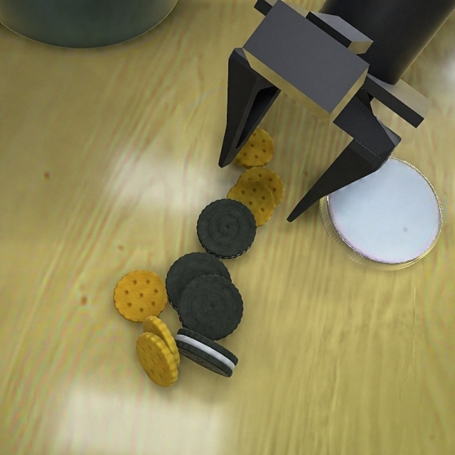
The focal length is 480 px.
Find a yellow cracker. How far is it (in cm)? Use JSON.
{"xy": [146, 294], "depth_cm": 30.6}
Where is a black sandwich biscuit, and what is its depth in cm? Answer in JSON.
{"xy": [228, 225], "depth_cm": 31.9}
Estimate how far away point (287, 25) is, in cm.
17.7
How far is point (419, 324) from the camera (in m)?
0.328
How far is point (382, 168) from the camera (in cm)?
35.2
